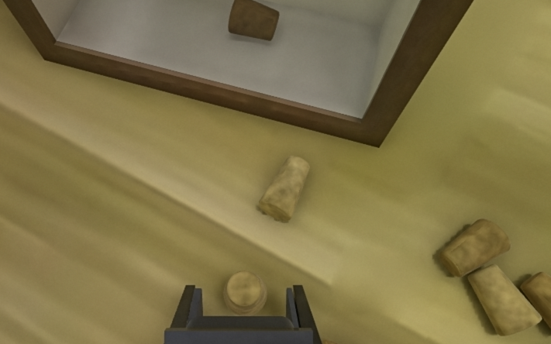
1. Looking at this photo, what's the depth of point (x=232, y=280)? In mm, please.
171mm
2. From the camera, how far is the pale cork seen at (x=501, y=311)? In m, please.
0.195m
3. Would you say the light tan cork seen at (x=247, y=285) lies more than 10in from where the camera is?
no
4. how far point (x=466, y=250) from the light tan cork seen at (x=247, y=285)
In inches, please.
4.5in
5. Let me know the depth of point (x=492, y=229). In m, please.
0.206m
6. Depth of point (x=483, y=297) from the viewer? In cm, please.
20.1cm
